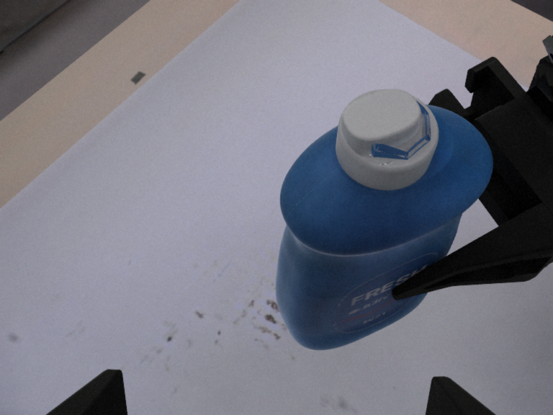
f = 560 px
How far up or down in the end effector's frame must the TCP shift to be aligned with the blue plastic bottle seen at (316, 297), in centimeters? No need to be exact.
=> Shift 6 centimeters down.
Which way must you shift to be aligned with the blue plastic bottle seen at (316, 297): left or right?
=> Right, no doubt.
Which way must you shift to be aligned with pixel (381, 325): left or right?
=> Right, no doubt.
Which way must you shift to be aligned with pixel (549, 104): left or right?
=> Right, no doubt.
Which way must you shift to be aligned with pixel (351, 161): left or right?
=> Right, no doubt.
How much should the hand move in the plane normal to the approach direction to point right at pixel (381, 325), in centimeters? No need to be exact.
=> Shift 6 centimeters right and 12 centimeters down.
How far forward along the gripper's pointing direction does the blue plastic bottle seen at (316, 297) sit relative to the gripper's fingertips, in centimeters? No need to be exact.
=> Approximately 13 centimeters.
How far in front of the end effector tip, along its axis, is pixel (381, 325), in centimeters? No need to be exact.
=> 18 centimeters or so.
